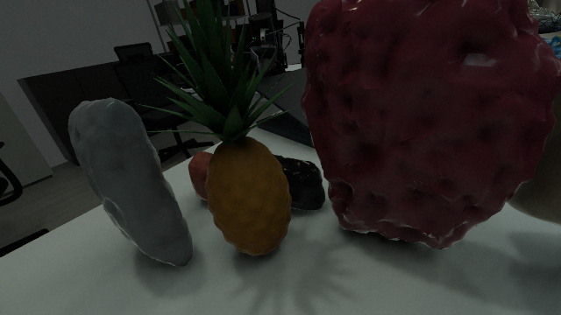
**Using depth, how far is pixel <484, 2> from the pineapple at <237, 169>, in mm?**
172 millimetres

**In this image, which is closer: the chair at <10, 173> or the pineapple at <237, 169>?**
the pineapple

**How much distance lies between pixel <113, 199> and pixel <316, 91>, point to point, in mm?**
189 millimetres

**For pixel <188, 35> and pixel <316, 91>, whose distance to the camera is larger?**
pixel <316, 91>

